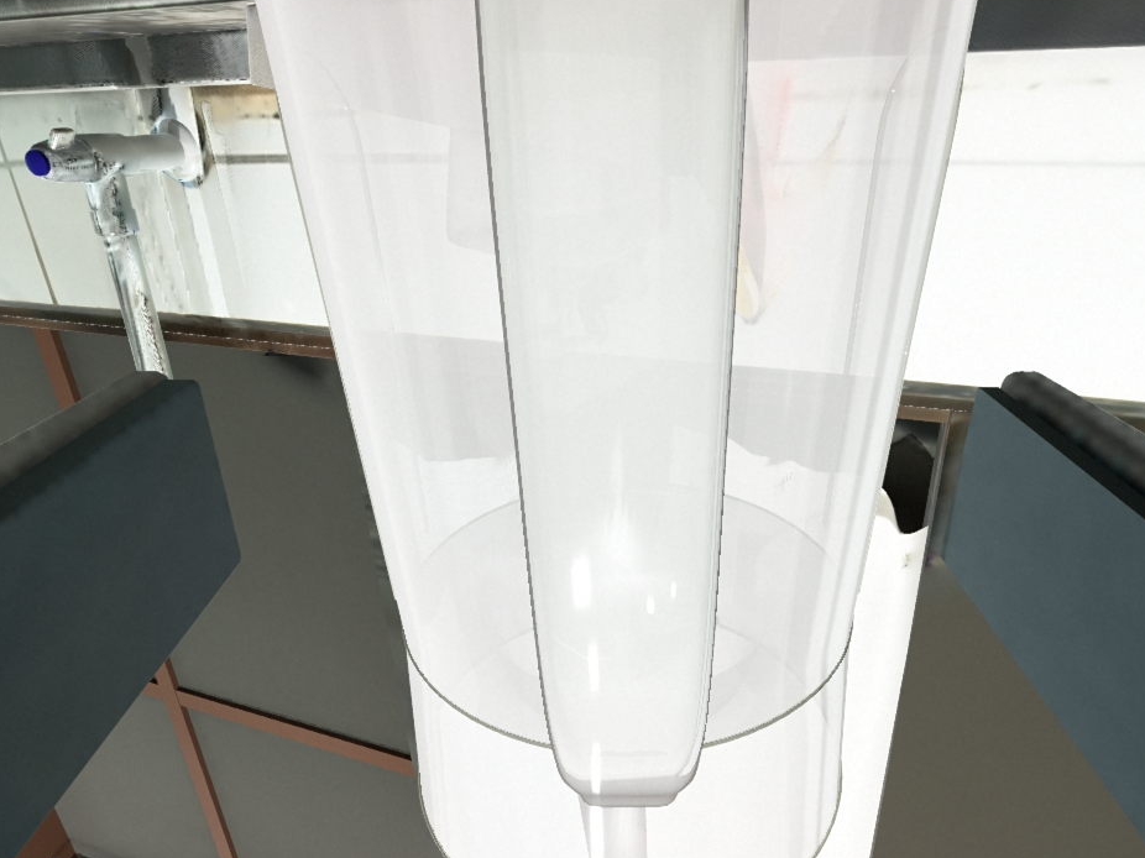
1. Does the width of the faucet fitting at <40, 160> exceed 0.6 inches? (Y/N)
Y
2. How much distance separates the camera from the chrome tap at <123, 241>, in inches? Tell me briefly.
Roughly 19.4 inches.
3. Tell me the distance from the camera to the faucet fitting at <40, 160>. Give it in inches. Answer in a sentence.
The camera is 17.2 inches from the faucet fitting at <40, 160>.
